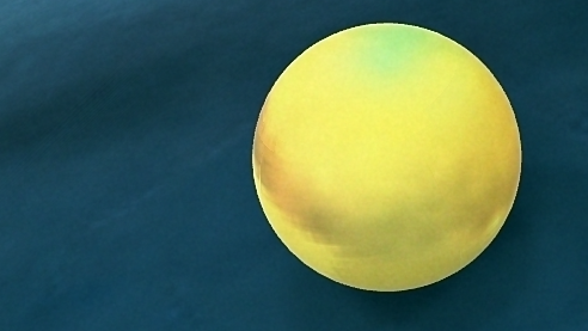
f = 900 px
Between the point at <103, 209> and the yellow ball seen at <410, 145>, the object deeper in the scene is the point at <103, 209>.
The segment joining the point at <491, 216> and the yellow ball seen at <410, 145> has a length of two centimetres.
Measured point to point, the point at <103, 209> and the point at <477, 207> are twelve centimetres apart.
